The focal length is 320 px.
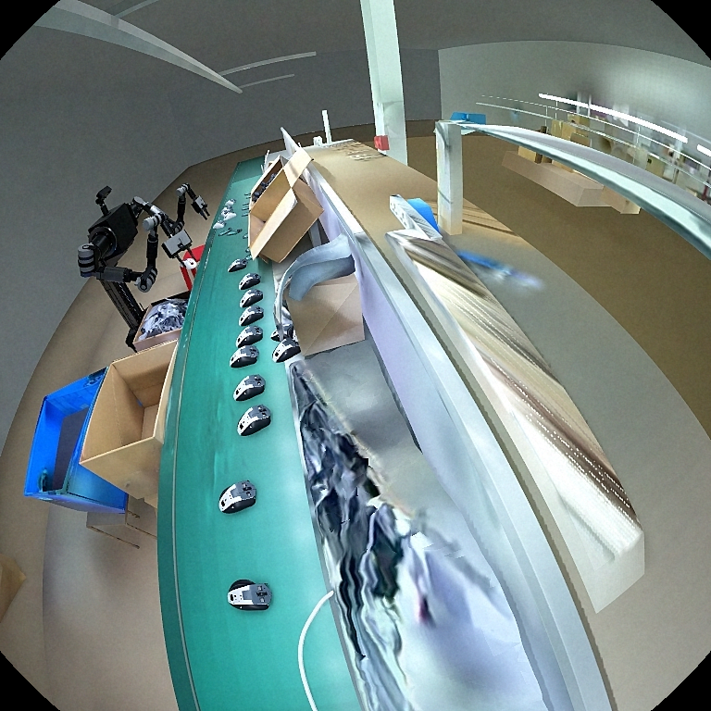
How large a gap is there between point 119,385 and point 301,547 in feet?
3.586

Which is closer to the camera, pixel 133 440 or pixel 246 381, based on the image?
pixel 246 381

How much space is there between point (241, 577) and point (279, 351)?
2.357ft

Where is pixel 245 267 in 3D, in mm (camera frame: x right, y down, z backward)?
(-575, -463, -1560)

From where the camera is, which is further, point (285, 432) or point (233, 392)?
point (233, 392)

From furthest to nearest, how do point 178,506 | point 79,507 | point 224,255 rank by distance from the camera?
point 224,255
point 79,507
point 178,506

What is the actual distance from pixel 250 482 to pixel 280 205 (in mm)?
1151

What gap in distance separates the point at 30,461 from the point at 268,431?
1166mm

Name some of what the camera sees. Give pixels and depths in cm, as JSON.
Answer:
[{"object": "computer mouse", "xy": [258, 596], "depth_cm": 54.9}]

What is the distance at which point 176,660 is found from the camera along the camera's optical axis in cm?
42.7

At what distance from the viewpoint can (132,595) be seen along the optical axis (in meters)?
1.064

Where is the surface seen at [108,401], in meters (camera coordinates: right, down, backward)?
(-1.016, 0.189, -1.029)

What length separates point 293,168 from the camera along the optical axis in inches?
54.91

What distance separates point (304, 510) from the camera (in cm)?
71.8

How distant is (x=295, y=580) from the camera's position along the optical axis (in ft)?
1.960

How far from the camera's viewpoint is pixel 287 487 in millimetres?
764

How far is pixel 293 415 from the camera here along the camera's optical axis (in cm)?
91.7

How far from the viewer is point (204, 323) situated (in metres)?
1.280
